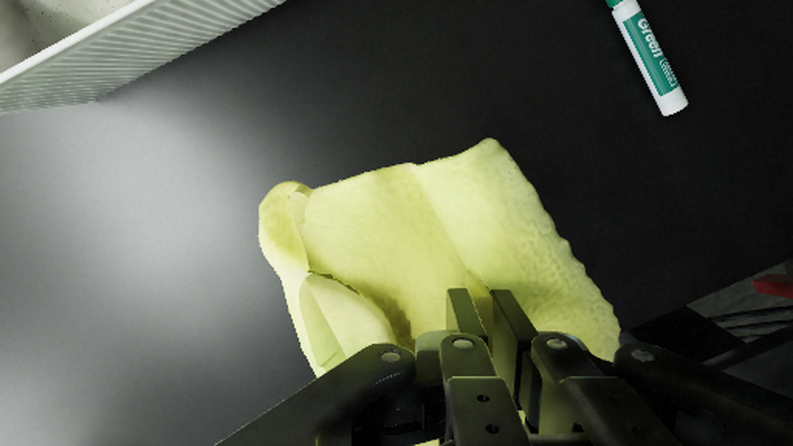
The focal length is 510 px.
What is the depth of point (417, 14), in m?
0.38
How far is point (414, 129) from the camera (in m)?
0.40
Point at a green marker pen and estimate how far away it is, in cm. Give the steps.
Location: (632, 13)
Edge pixels: (621, 1), (676, 112)
Size in pixels = √((676 − 621)² + (112 − 1)²) = 124 px
Physical size ≈ 9.3 cm
Distance from the camera = focal length × physical size / size in pixels = 510 × 9.3 / 124 = 38.2 cm
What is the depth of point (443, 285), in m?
0.17
